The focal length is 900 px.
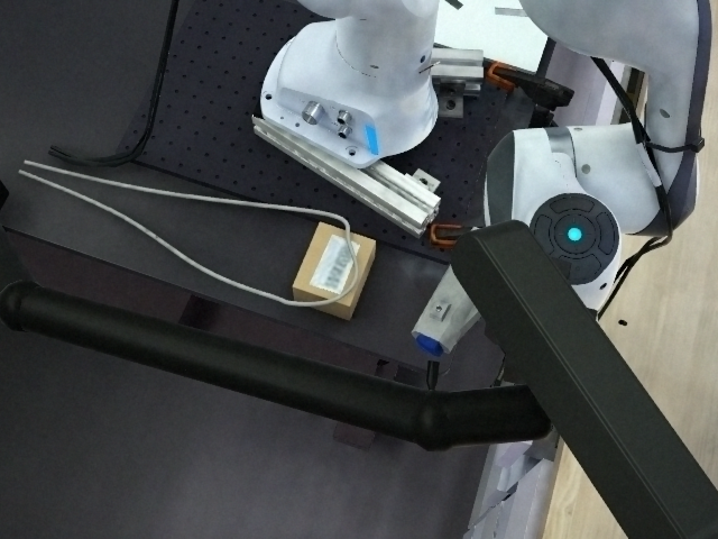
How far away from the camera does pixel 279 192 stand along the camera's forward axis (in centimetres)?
115.6

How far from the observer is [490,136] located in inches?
46.91

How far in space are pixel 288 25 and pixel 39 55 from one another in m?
0.347

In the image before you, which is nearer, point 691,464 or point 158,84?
point 691,464

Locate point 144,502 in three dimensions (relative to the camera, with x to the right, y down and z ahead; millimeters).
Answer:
(-409, 443, 1717)

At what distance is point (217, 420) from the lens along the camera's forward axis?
1780 millimetres

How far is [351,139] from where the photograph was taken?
110.9 cm

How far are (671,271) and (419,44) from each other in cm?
37.1

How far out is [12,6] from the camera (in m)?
1.279

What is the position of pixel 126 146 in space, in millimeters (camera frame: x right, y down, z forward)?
(-304, -161, 1179)

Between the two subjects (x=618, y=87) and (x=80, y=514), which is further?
(x=80, y=514)

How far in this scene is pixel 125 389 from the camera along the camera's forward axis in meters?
1.800

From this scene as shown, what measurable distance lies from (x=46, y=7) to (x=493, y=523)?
3.136ft

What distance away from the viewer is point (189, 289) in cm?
111.7

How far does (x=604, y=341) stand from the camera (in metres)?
0.408

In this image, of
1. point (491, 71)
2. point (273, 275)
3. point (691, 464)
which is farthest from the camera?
point (491, 71)

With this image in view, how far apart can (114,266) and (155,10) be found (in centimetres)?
39.1

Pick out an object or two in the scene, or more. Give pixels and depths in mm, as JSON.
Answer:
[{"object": "small carton", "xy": [328, 245], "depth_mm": 1085}]
